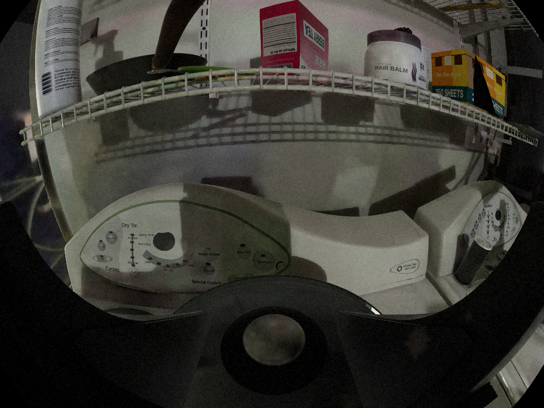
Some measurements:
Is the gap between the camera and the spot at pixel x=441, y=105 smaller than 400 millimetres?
yes
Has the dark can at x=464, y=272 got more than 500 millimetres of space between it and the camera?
no
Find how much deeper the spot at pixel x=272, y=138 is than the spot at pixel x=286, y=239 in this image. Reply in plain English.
It's 247 millimetres deeper.
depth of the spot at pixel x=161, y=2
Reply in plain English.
Its depth is about 333 millimetres.
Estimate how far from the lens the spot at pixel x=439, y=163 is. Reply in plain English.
Estimated at 632 millimetres.
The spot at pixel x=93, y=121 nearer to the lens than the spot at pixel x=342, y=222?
no
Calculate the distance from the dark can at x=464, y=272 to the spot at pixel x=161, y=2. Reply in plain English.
My estimate is 903 millimetres.
